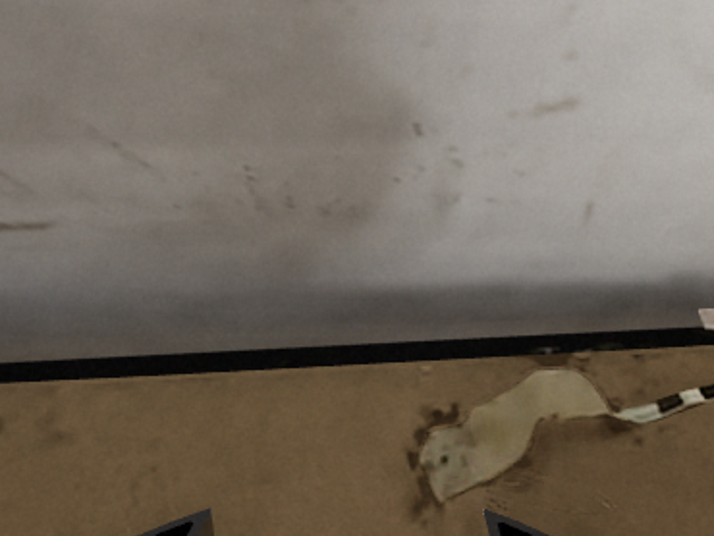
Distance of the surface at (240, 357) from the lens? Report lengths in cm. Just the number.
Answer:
18.3
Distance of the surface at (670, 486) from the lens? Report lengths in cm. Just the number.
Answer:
16.1
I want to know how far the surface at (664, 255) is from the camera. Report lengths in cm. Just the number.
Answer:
18.3
